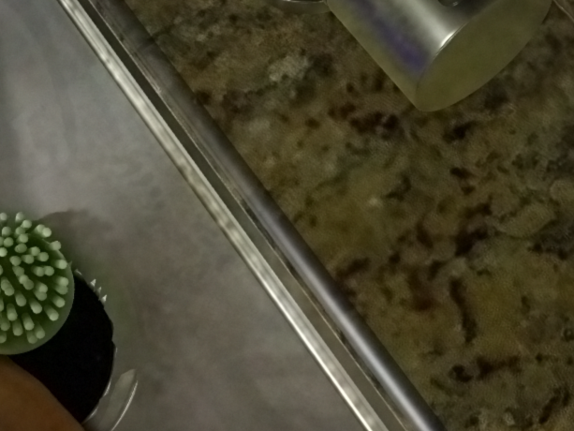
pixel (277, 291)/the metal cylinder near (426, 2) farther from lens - Pixel (277, 291).
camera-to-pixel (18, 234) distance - 51 cm.
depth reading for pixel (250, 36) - 38 cm.
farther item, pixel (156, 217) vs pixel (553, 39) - Pixel (156, 217).
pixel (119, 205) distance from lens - 54 cm.
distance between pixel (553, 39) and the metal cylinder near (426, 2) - 10 cm.
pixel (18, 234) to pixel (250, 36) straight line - 18 cm.
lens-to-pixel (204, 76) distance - 38 cm.
